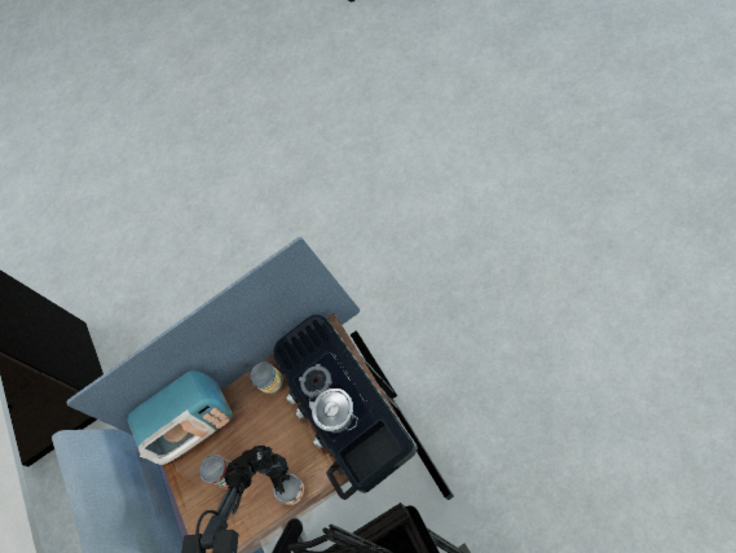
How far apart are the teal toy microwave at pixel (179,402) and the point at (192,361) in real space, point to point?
0.3 ft
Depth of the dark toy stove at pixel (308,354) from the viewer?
6.2 ft
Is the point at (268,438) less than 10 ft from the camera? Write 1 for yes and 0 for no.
1
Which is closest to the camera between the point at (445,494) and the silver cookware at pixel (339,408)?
the silver cookware at pixel (339,408)
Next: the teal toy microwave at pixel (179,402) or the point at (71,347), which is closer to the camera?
the teal toy microwave at pixel (179,402)
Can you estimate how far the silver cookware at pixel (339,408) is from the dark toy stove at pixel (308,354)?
0.7 ft
